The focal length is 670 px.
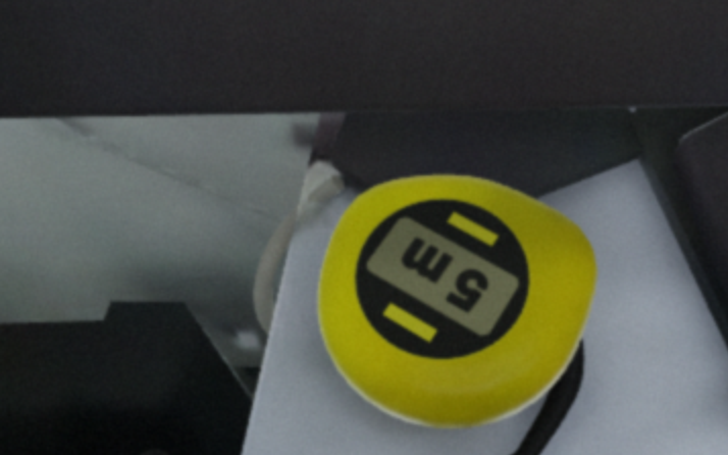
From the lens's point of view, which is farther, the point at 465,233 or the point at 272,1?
the point at 465,233

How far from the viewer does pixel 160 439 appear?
49.2 centimetres

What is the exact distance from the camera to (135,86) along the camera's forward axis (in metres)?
0.09

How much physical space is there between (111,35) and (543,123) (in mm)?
164

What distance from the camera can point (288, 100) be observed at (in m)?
0.09

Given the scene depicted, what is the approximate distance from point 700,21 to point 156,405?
19.46 inches

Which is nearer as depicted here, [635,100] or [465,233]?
[635,100]

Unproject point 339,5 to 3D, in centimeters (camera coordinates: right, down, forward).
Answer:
(-0.2, -2.5, 7.6)

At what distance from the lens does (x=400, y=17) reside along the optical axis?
77mm

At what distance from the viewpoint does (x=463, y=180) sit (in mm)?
168

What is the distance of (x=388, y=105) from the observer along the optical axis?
8.6cm

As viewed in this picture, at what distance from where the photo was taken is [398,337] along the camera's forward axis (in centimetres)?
14.7

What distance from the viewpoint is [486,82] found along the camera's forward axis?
8.2cm

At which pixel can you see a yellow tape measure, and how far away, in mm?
[402,333], 148 mm

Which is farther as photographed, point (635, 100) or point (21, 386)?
point (21, 386)

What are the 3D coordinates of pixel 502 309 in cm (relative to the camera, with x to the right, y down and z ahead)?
(3.2, 1.8, 14.8)

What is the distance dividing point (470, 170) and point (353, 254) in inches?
2.66

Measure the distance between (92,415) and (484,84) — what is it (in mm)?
498
